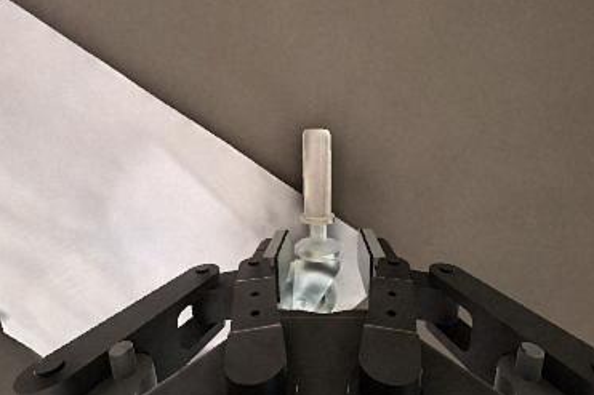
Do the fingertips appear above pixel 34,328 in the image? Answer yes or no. yes
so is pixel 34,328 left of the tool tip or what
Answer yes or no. yes
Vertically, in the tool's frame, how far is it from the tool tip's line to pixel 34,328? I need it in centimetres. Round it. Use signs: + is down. 9
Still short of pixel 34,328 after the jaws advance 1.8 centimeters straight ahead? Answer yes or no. yes
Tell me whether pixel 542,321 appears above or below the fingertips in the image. below
